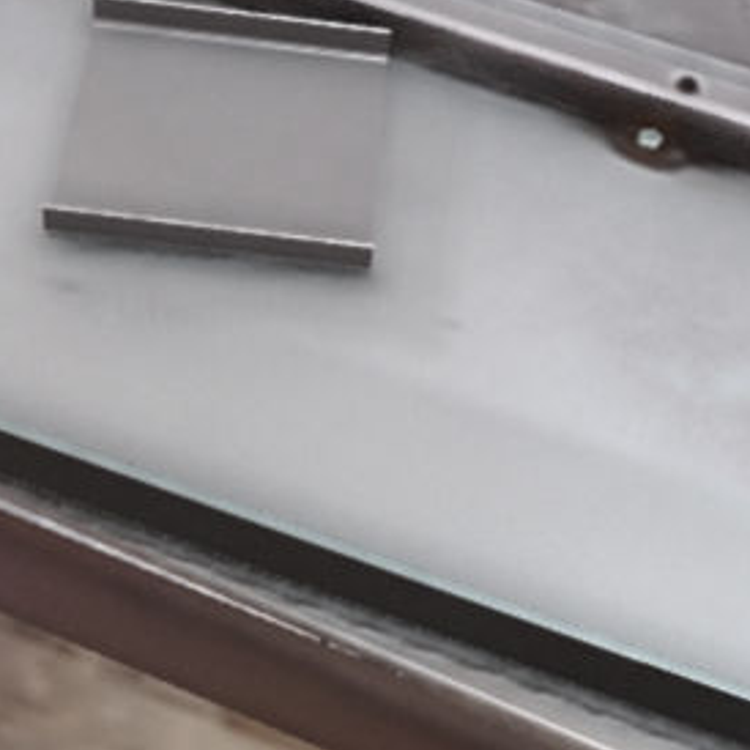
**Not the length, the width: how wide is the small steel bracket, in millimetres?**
80 millimeters

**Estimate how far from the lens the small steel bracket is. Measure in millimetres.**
455 millimeters

